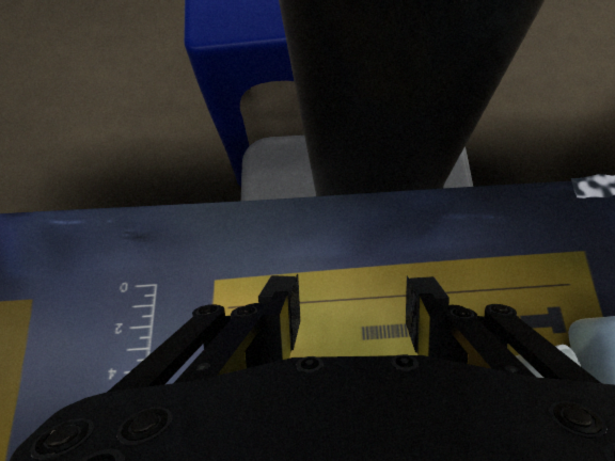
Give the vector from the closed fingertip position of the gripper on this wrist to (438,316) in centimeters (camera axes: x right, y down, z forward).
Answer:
(1.7, -0.1, -3.4)

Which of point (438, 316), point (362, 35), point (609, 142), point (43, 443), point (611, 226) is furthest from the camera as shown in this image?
point (609, 142)

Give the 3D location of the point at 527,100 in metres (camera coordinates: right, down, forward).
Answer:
(0.683, -0.401, 1.059)

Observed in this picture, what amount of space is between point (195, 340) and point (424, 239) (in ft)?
0.436

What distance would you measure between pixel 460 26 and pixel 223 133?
0.767m

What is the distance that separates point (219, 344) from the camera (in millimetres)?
78

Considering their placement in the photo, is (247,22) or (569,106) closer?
(247,22)

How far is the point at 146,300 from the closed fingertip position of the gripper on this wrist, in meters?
0.115

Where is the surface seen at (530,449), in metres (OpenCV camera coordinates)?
(0.028, 0.027, 0.043)

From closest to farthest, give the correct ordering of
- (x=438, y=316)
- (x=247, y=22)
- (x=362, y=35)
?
(x=438, y=316) < (x=362, y=35) < (x=247, y=22)

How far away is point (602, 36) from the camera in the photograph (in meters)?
1.112

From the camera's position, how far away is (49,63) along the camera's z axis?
1.284 m

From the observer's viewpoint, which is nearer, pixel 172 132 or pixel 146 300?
pixel 146 300

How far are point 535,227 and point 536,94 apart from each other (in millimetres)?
1148

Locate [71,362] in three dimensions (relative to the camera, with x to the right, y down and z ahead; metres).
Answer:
(-0.108, 0.061, 0.181)

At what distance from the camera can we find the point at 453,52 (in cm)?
14.1

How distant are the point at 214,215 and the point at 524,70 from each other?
4.166 ft

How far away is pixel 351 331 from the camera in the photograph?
0.171 meters

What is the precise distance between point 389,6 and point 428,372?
12.3 centimetres

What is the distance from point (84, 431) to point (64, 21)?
1.690 m

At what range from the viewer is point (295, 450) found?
0.046m

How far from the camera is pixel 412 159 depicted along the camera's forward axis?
218 mm

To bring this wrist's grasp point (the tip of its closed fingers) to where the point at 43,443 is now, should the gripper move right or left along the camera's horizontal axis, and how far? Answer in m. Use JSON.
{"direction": "left", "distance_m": 0.049}

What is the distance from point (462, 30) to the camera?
13.1cm

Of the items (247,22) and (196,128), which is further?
(196,128)

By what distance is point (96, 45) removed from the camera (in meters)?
1.294

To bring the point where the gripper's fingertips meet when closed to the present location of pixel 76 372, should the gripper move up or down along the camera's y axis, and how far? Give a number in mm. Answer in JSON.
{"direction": "down", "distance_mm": 44}
